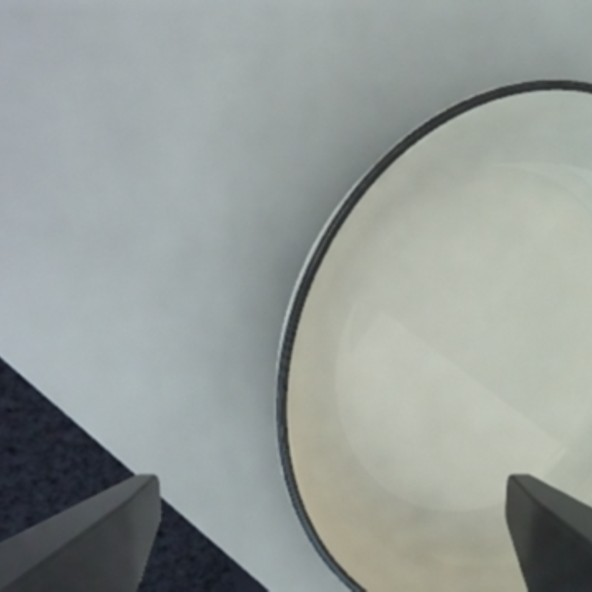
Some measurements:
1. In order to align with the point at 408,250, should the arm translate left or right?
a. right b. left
a. right
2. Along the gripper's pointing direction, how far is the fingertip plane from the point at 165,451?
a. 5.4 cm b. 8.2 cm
a. 5.4 cm
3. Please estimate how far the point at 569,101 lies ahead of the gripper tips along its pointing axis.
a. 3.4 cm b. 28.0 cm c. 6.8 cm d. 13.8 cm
c. 6.8 cm
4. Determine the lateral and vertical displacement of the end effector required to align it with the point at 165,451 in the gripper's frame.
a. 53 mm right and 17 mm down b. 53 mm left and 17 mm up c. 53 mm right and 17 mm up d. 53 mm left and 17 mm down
d. 53 mm left and 17 mm down
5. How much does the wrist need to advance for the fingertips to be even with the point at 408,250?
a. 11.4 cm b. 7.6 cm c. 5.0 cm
b. 7.6 cm
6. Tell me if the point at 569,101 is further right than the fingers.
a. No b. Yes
b. Yes
